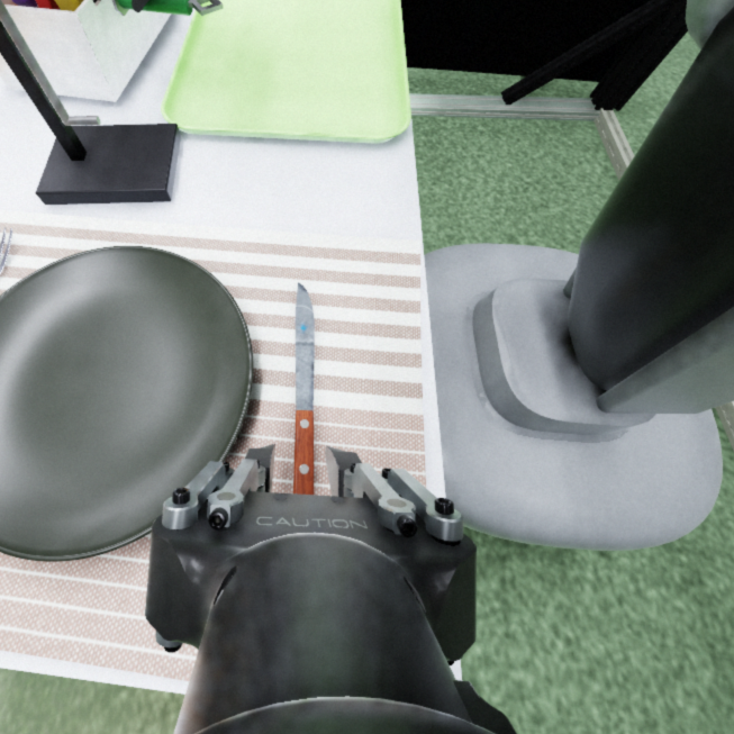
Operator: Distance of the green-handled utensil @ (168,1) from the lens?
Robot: Approx. 0.239 metres
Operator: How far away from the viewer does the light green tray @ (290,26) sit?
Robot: Approx. 0.384 metres
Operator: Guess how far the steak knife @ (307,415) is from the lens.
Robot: Approx. 0.247 metres
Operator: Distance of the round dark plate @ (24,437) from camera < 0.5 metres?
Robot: Yep
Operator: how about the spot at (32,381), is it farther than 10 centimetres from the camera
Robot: Yep
